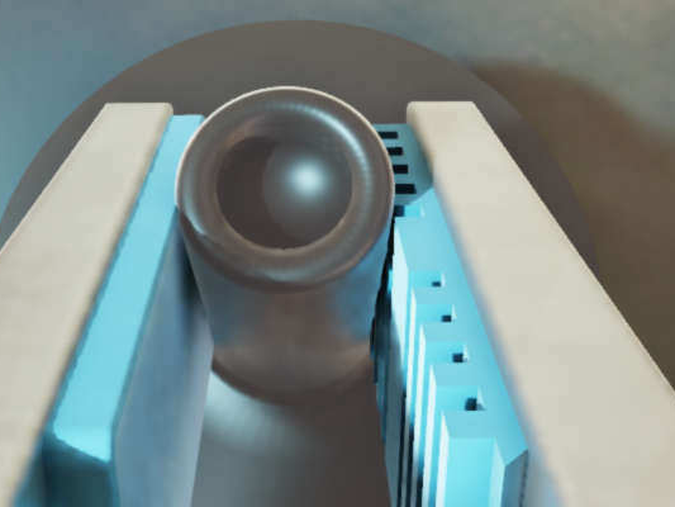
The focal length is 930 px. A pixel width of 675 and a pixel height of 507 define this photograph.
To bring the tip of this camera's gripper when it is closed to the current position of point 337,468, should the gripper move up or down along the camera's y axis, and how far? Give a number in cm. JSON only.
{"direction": "down", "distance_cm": 2.3}

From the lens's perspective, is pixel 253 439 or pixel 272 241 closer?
pixel 272 241

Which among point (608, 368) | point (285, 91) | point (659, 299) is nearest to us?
point (608, 368)

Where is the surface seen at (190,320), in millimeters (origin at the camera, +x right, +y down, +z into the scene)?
(-11, 5, 67)

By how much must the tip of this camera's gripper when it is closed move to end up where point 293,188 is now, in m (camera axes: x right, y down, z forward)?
(0.001, -0.002, -0.020)

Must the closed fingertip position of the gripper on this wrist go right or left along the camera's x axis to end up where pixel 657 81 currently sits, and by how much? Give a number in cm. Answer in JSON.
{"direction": "right", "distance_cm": 5.3}

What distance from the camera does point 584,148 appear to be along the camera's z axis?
5.58 inches

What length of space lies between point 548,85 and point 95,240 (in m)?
0.104

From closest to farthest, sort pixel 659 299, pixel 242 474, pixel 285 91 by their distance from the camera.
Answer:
1. pixel 285 91
2. pixel 242 474
3. pixel 659 299

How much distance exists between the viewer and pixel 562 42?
5.74 inches

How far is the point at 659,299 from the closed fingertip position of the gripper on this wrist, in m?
0.072

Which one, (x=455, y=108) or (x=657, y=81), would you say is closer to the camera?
(x=455, y=108)

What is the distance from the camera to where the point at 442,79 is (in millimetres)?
102

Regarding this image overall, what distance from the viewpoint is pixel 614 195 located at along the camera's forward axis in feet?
0.459

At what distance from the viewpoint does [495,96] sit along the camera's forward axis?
4.00 inches

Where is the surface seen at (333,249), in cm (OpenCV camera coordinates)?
(0.0, 0.0, 6.0)

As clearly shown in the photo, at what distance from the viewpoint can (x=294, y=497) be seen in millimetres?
89

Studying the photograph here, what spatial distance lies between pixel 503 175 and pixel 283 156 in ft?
0.051

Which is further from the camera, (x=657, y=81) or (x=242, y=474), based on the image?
(x=657, y=81)

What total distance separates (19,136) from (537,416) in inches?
5.07

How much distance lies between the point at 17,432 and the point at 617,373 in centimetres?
2.6

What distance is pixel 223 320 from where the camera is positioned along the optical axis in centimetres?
7.3

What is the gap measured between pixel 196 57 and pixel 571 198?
43 millimetres

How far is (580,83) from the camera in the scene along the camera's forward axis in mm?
144

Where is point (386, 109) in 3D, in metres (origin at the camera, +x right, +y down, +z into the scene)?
(0.005, -0.015, 0.100)

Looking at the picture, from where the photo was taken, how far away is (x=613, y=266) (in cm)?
13.8

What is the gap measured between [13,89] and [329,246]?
110 mm
